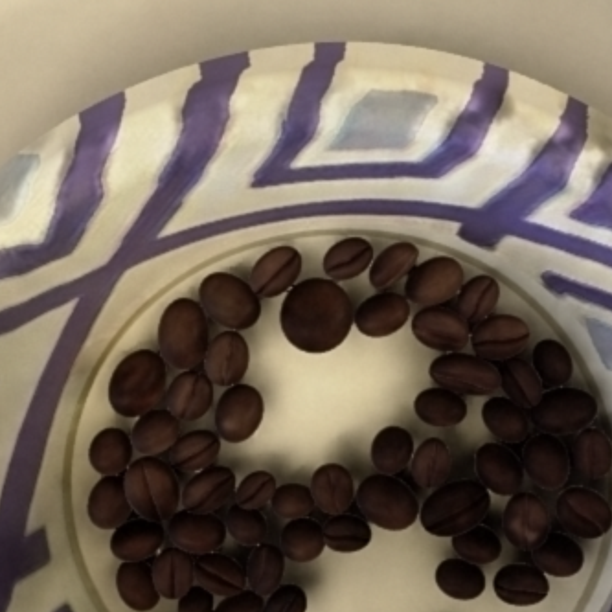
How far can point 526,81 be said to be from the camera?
0.307 feet

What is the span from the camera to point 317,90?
9.3 centimetres

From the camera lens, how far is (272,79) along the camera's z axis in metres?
0.093

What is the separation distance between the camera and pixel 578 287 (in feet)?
0.394

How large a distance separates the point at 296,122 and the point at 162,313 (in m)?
0.051

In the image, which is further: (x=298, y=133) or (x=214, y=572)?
(x=214, y=572)

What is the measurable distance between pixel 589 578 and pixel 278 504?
0.195ft

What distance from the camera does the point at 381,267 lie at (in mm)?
125

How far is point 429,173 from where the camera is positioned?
0.344 ft

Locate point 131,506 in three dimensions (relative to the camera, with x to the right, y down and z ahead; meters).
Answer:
(-0.030, 0.035, 0.141)

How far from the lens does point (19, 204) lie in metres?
0.099

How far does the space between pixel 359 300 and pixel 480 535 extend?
0.156ft

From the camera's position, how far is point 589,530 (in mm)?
135

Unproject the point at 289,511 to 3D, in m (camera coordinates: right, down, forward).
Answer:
(-0.002, 0.036, 0.139)

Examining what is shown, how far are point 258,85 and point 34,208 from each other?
0.032 metres
